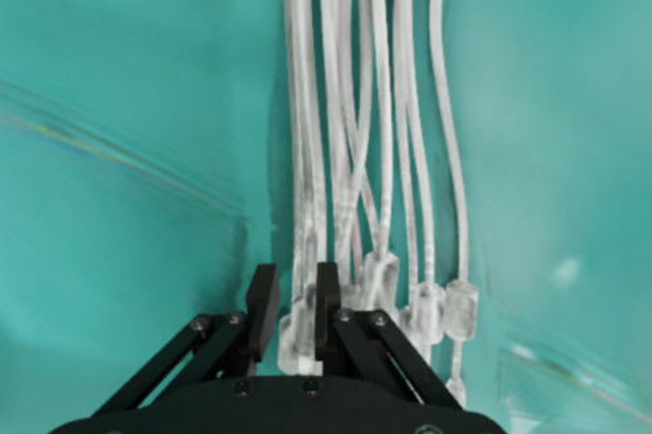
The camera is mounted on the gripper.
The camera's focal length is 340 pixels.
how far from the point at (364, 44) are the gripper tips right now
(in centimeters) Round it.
My estimate: 9 cm.
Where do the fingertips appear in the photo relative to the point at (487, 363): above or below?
The fingertips appear above the point at (487, 363) in the photo.
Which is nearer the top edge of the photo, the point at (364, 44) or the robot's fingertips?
The point at (364, 44) is nearer the top of the photo than the robot's fingertips.
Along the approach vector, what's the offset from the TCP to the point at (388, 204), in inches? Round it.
About 1 in.
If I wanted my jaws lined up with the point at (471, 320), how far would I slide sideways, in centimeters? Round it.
Something like 9 cm right.
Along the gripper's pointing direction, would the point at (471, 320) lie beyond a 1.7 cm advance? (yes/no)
yes
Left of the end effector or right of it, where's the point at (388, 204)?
The point at (388, 204)? right.
